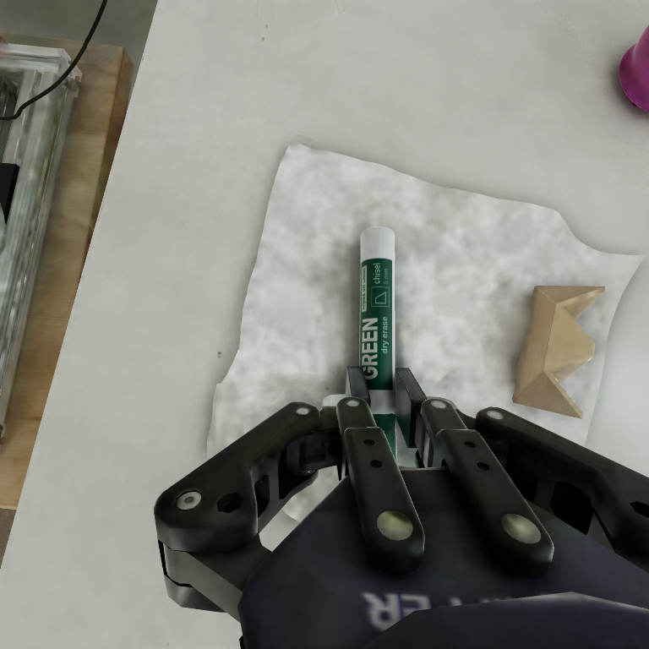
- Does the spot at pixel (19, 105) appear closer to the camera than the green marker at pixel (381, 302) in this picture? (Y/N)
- N
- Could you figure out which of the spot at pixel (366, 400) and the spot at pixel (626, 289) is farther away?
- The spot at pixel (626, 289)
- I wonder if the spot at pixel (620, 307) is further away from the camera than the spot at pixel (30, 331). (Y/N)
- N
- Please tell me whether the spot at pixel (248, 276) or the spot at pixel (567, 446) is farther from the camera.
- The spot at pixel (248, 276)
